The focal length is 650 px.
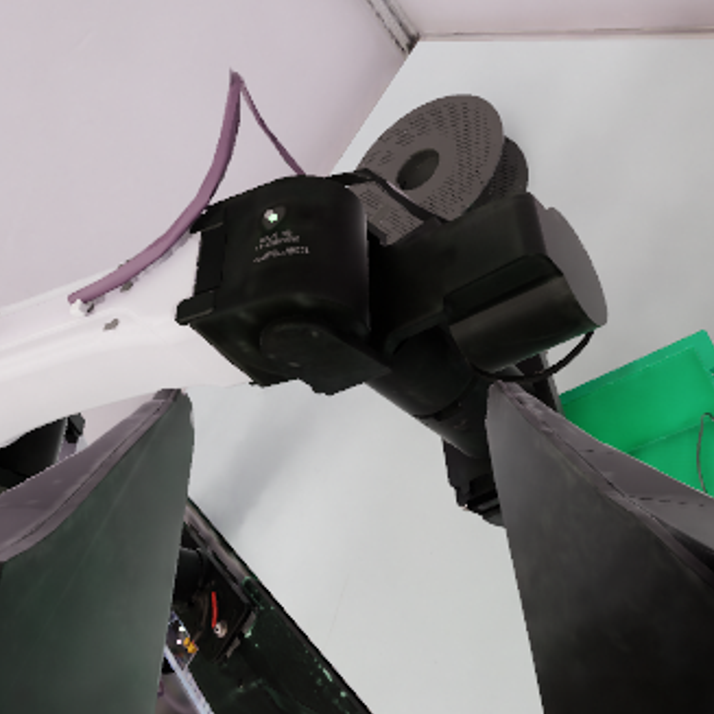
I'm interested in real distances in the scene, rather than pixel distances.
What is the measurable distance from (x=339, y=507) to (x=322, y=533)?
32 mm

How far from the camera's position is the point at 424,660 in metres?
0.539

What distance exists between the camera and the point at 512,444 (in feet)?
0.423

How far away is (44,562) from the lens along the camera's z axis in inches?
2.93

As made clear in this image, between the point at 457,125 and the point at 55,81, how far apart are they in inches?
18.26

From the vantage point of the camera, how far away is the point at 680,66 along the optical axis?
65.7cm

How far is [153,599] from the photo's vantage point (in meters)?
0.116

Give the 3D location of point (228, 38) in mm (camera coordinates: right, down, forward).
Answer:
(-168, -412, 865)

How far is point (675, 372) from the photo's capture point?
412 millimetres

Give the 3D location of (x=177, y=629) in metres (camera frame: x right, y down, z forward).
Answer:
(-0.212, 0.325, 0.761)

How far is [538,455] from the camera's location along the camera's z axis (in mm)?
113

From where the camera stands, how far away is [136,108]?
82.6 cm

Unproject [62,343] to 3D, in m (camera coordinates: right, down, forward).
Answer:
(-0.133, -0.005, 0.294)

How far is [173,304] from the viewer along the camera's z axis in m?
0.270
